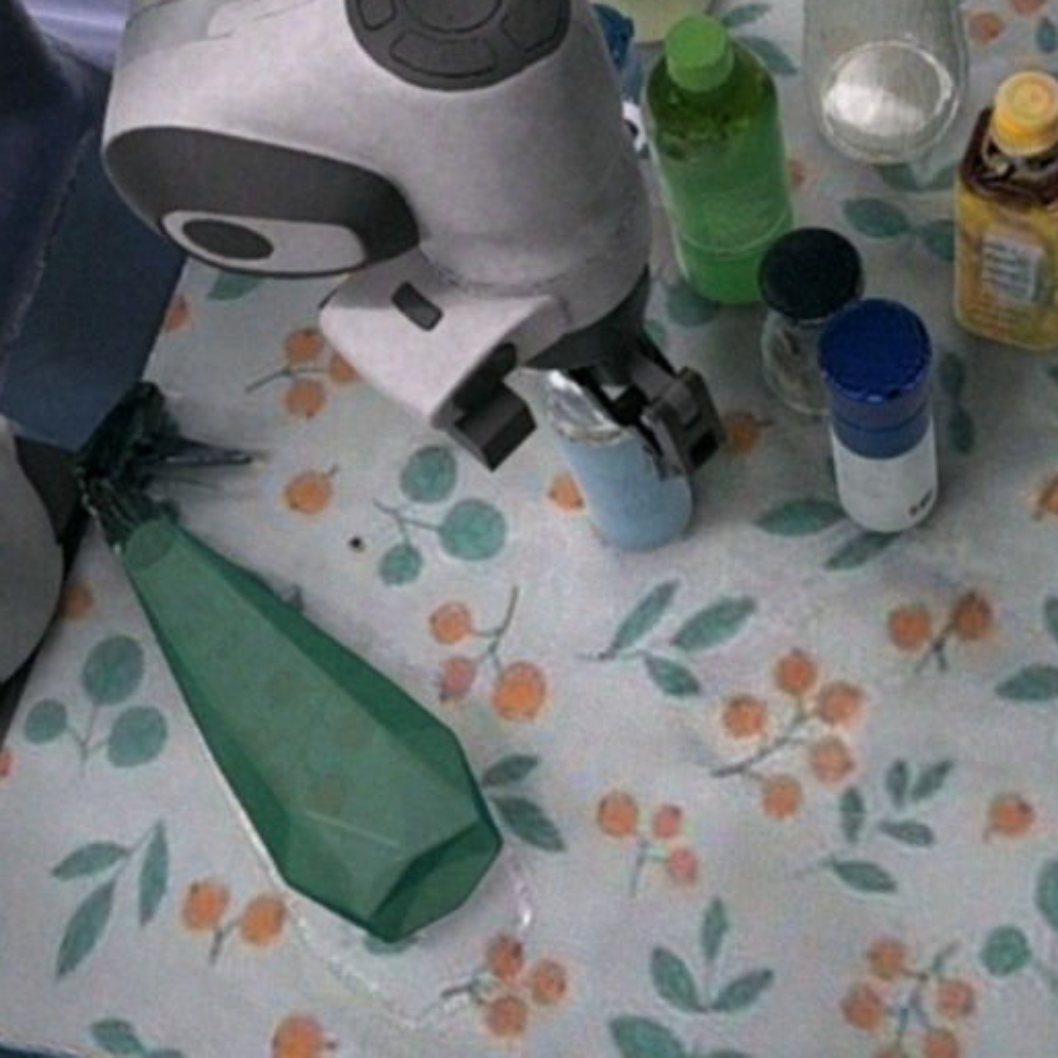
How far is the translucent green container seen at (365, 791) from me, looking through this camera?
Answer:
1079 mm
If you measured straight from the blue-capped white bottle seen at (902, 464) to the translucent green container seen at (365, 791) with a ruler, what would you get?
Answer:
282 mm
Would you mind estimating how wide the translucent green container seen at (365, 791) is?
Answer:
87 mm
distance from camera to the green bottle seen at (717, 159)?
Answer:
1105 mm
What is the maximum extent of the translucent green container seen at (365, 791)?
Answer:
205 mm
Estimate the real-world distance between the clear glass vase seen at (867, 13) and the yellow bottle seen at (1013, 194).
Answer:
127 mm
